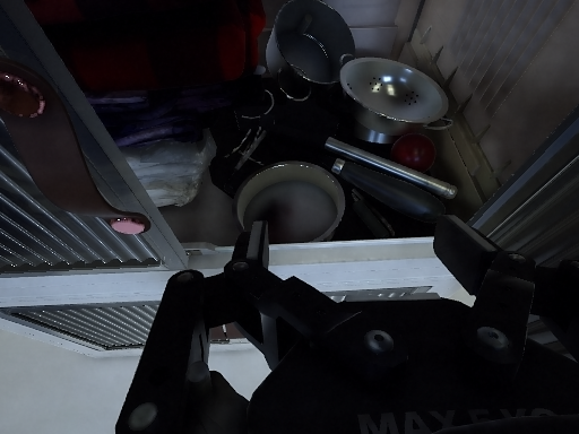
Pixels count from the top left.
Euclidean distance the small colander at pixel (368, 85) to the round metal cookware at pixel (299, 62) (inches): 3.0
the spot at pixel (333, 159) camera range (inches): 10.8
Euclidean distance the dark-handled utensil at pixel (418, 200) to the spot at pixel (210, 406) (inches): 8.9
the round metal cookware at pixel (299, 62) or the dark-handled utensil at pixel (418, 200) nearer camera: dark-handled utensil
depth of the small colander at pixel (368, 85) (inches): 12.4
the spot at pixel (499, 90) z-depth (inches): 8.9
spatial distance the spot at pixel (10, 121) to the spot at pixel (545, 25) (inches): 10.8
far object the spot at pixel (225, 115) vs the spot at pixel (545, 25): spot at pixel (225, 115)
